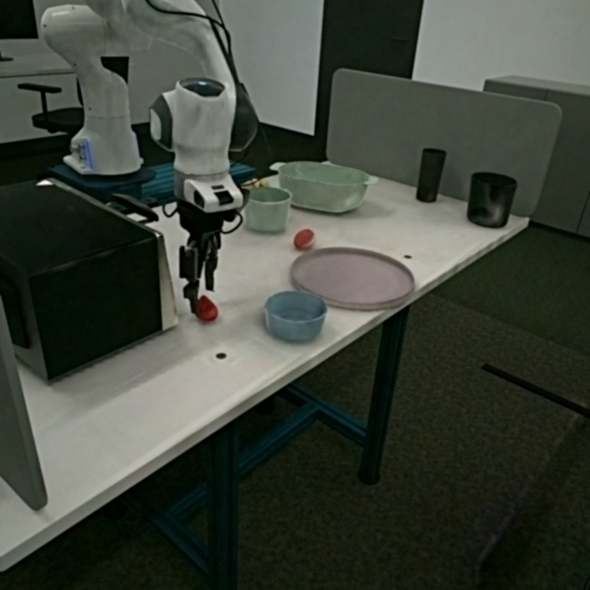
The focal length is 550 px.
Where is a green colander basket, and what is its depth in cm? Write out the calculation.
Position in the image: (321, 188)
Endpoints: (278, 180), (365, 194)
Span in the image = √((365 − 278)² + (194 − 180)²) = 88 px
Real span ≈ 24.4 cm
Distance = focal length × real span / span in the image = 550 × 24.4 / 88 = 152.5 cm
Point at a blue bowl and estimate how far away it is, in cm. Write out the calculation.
Position in the image: (291, 317)
Endpoints: (266, 316), (325, 316)
Span in the image = 325 − 266 = 59 px
Real span ≈ 10.5 cm
Distance = focal length × real span / span in the image = 550 × 10.5 / 59 = 97.9 cm
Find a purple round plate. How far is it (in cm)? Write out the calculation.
Position in the image: (364, 274)
Endpoints: (291, 272), (415, 284)
Span in the image = √((415 − 291)² + (284 − 272)²) = 125 px
Real span ≈ 27.0 cm
Distance = focal length × real span / span in the image = 550 × 27.0 / 125 = 118.8 cm
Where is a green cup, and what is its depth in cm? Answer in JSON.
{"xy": [263, 203], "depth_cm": 134.6}
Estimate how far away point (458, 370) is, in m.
2.19
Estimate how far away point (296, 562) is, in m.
1.42
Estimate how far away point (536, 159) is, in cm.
153.2
